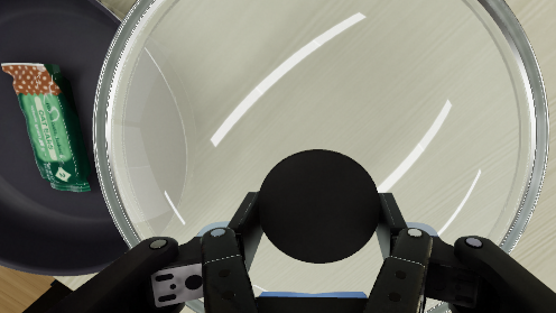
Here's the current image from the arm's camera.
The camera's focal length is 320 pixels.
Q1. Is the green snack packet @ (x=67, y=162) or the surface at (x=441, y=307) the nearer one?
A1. The surface at (x=441, y=307)

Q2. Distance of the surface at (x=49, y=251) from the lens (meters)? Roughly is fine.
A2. 0.37 m

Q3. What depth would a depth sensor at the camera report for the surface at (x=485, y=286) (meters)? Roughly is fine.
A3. 0.10 m

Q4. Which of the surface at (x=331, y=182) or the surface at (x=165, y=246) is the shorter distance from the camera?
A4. The surface at (x=165, y=246)

